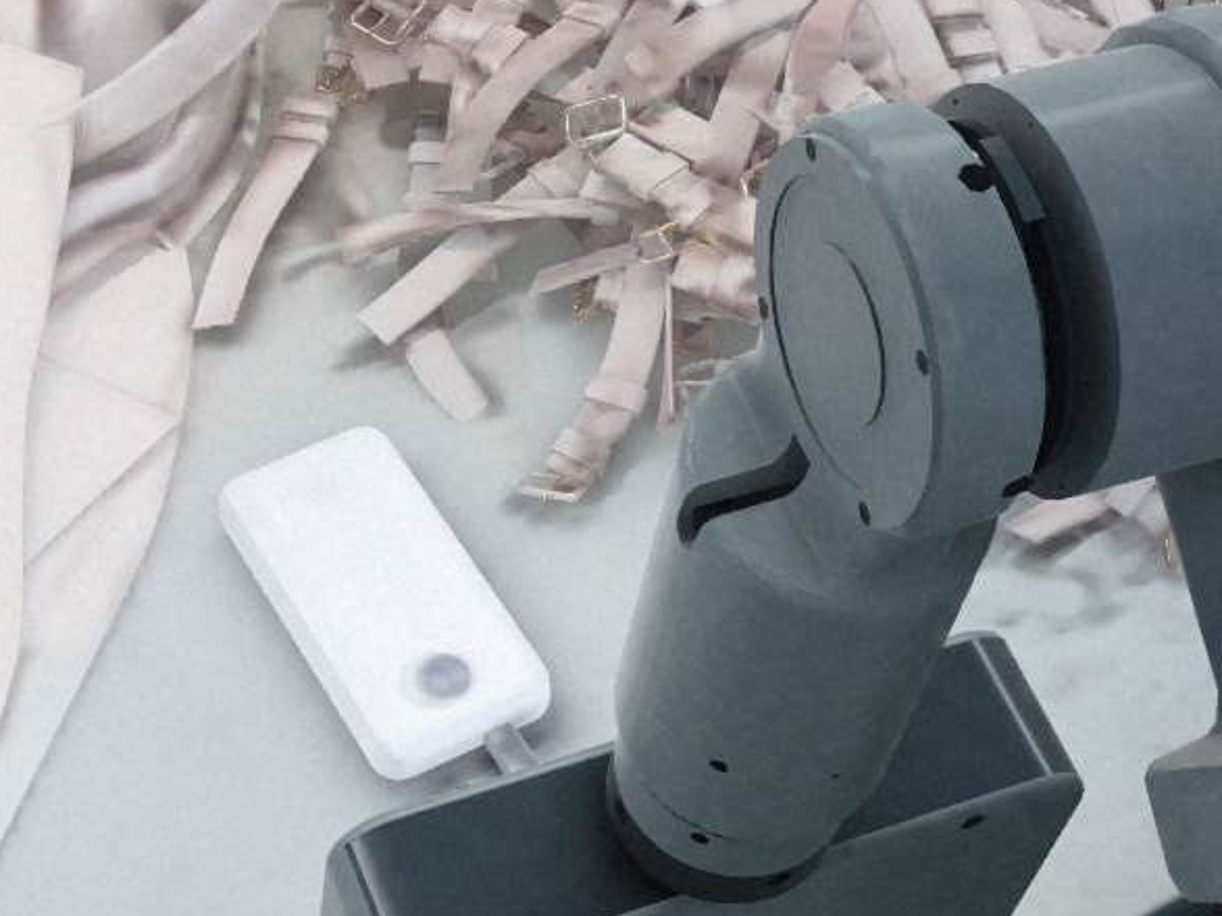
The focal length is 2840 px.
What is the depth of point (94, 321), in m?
1.18
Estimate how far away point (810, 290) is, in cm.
43.6
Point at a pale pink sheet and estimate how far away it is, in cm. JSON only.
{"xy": [73, 604], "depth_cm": 108.8}
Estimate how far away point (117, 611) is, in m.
1.09
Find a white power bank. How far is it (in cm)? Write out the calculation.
Pixel: (444, 675)
Endpoints: (310, 668), (474, 566)
Size in the image = √((474 − 310)² + (668 − 566)²) = 193 px
True size ≈ 7.3 cm
Depth = focal length × true size ÷ size in the image = 2840 × 7.3 ÷ 193 = 107.4 cm
